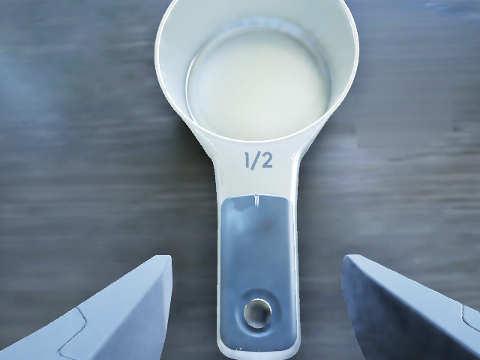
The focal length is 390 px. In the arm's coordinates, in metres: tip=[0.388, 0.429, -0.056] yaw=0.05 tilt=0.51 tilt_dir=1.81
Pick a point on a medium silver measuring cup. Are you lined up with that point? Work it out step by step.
Medium silver measuring cup: at (286, 71)
Spot straight below the gripper: (258, 271)
Offset right in the picture: about 0.012 m
Offset up in the picture: about 0.085 m
Picture right, in the arm's axes = (cos(yaw), sin(yaw)) = (cos(0.05), sin(0.05)) = (0.999, 0.050)
Picture up, in the arm's axes = (-sin(yaw), cos(yaw)) = (-0.050, 0.999)
Move = offset right * picture right + offset up * picture up = 0.012 * (0.999, 0.050) + 0.085 * (-0.050, 0.999) = (0.008, 0.086) m
New position = tip + move = (0.388, 0.429) + (0.008, 0.086) = (0.396, 0.515) m
Length of the move = sqrt(0.008^2 + 0.086^2) = 0.086 m
Lined up (within 0.02 m)? 0.086 >= 0.02, so no
